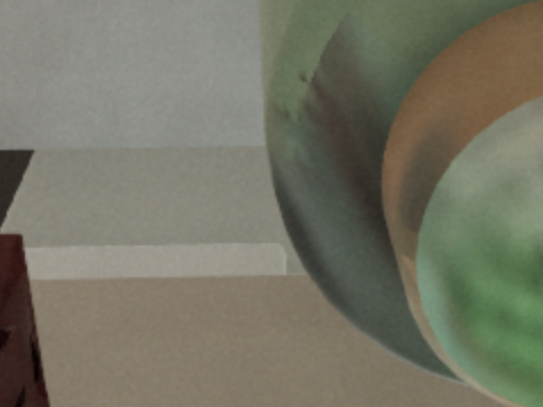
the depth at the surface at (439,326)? 10.7 cm
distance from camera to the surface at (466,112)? 10.3 cm
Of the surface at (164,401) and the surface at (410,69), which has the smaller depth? the surface at (410,69)
